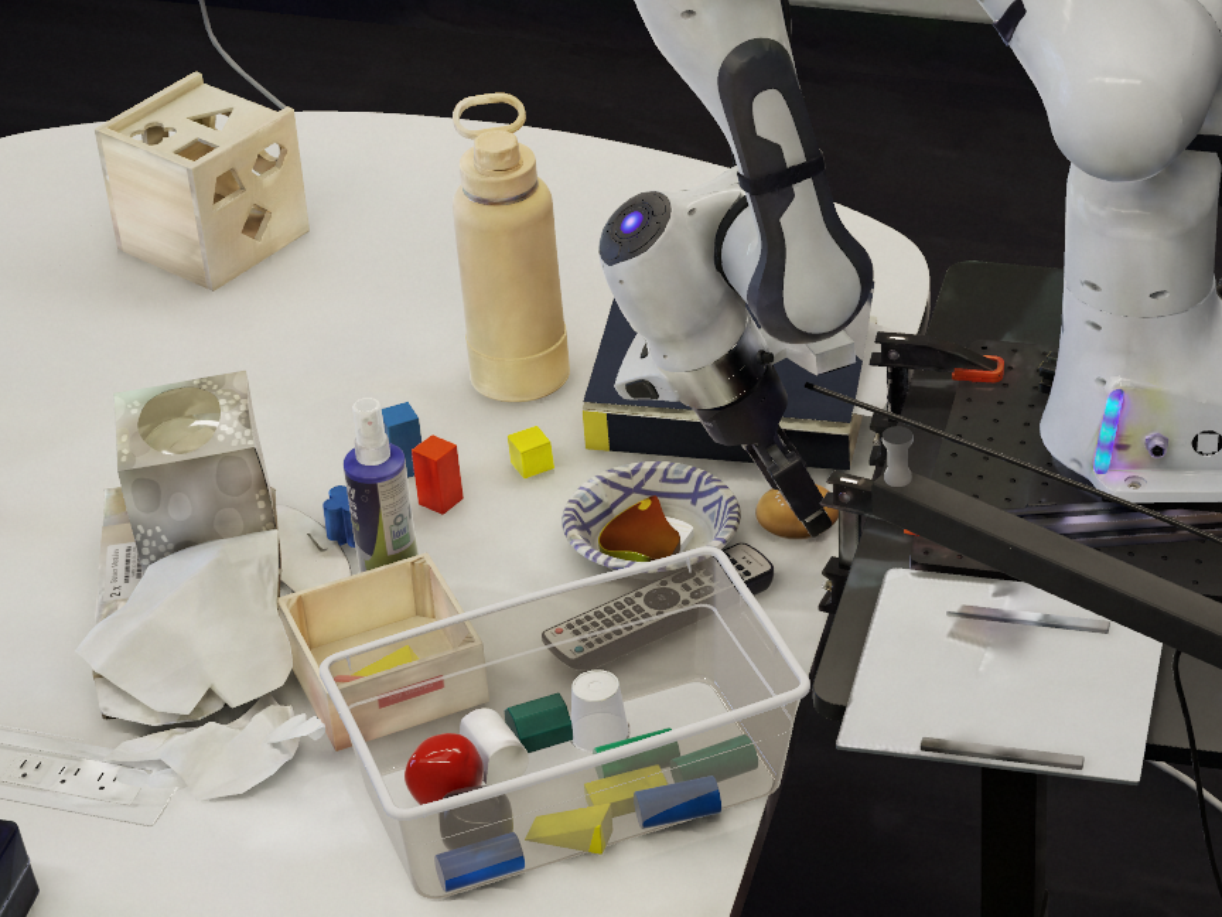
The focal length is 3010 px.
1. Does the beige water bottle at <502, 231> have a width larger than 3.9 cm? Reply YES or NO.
YES
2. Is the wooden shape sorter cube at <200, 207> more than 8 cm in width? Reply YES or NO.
YES
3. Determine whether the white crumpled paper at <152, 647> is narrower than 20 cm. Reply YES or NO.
YES
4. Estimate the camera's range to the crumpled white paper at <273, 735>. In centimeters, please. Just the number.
235
